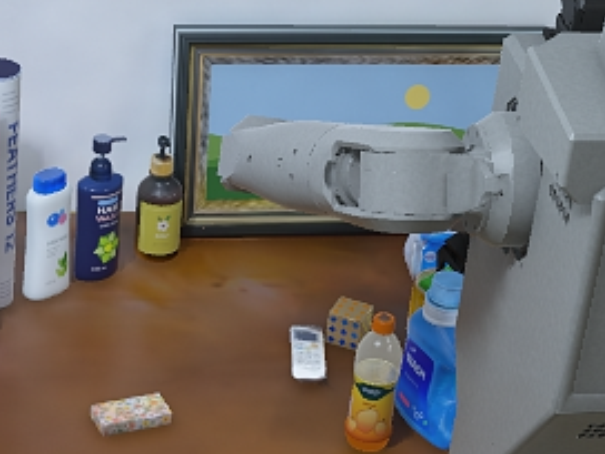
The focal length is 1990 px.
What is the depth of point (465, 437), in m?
2.519
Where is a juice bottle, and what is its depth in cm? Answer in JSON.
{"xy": [377, 428], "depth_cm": 281.0}
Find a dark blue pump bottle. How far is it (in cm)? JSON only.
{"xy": [90, 239], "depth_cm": 310.0}
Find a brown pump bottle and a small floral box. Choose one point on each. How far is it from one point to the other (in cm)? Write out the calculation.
Brown pump bottle: at (163, 237), depth ≈ 318.2 cm
Small floral box: at (136, 419), depth ≈ 282.3 cm
Difference in the image plane ≈ 28.6 cm
Depth difference = 318.2 − 282.3 = 35.9 cm
Total distance = √(difference in the image plane² + depth difference²) = √(28.6² + 35.9²) = 45.9 cm
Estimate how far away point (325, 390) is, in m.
2.954
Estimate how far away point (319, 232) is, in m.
3.304
